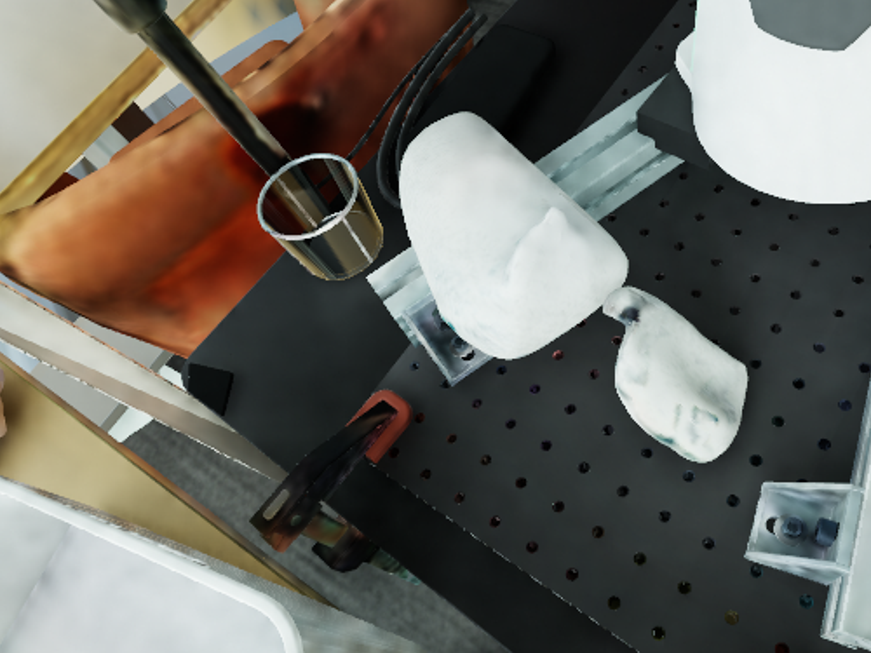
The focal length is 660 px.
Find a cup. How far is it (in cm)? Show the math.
Position in the image: (307, 216)
Endpoints: (280, 168), (372, 260)
Span in the image = sqrt((372 - 280)^2 + (260 - 168)^2) = 130 px
Physical span ≈ 8.6 cm
Depth = focal length * physical span / span in the image = 660 * 8.6 / 130 = 43.7 cm
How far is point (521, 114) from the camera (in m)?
0.509
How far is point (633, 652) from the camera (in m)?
0.329
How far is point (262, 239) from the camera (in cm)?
69.9
